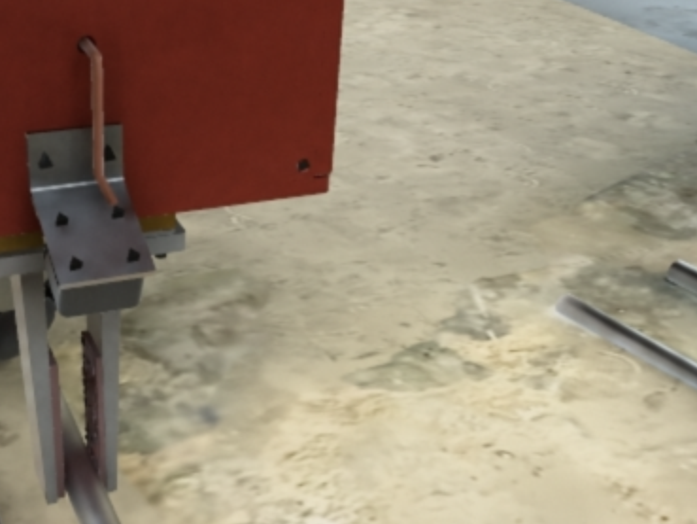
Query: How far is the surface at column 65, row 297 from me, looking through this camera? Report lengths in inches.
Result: 12.2 in
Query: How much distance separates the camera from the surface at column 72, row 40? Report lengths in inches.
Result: 12.2 in
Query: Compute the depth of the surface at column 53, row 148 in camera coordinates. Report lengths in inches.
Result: 12.5 in
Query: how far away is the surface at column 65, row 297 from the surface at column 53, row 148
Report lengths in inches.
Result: 1.7 in
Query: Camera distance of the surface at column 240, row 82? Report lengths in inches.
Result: 13.3 in
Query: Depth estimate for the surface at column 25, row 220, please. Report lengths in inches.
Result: 12.8 in
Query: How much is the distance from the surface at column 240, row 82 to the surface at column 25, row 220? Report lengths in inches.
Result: 2.9 in
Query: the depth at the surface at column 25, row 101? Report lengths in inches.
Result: 12.3 in
